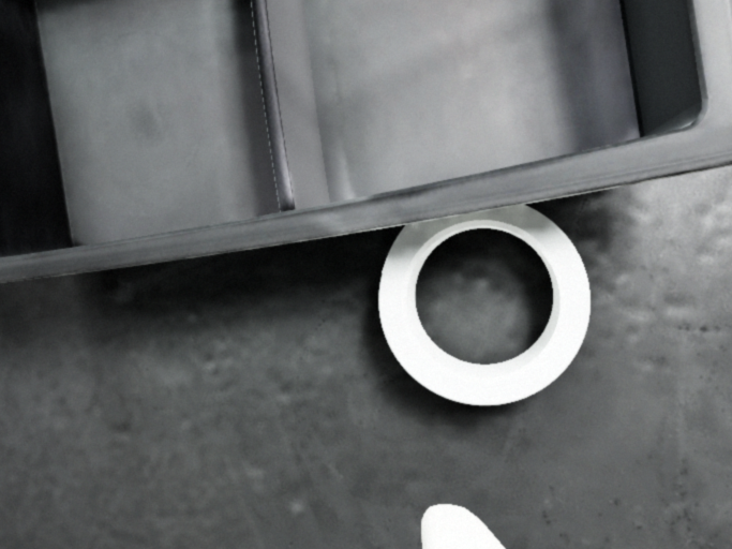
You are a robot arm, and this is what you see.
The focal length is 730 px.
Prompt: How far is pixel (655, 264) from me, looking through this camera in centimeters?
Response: 17.5 cm

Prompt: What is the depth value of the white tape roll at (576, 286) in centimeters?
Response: 16.0 cm

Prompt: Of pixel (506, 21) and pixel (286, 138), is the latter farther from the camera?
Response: no

